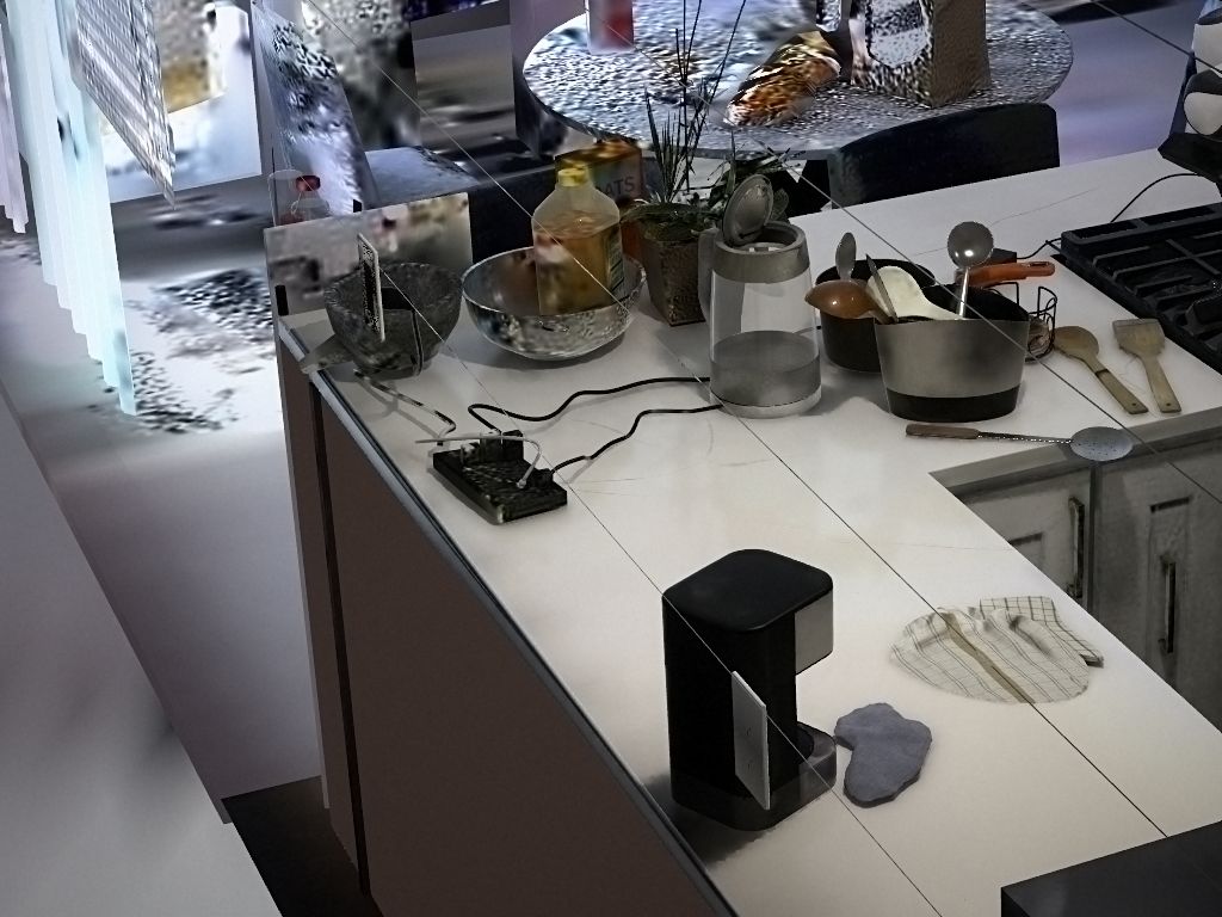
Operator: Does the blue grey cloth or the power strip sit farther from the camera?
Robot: The power strip.
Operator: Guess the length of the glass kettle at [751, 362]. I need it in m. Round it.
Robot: 0.3 m.
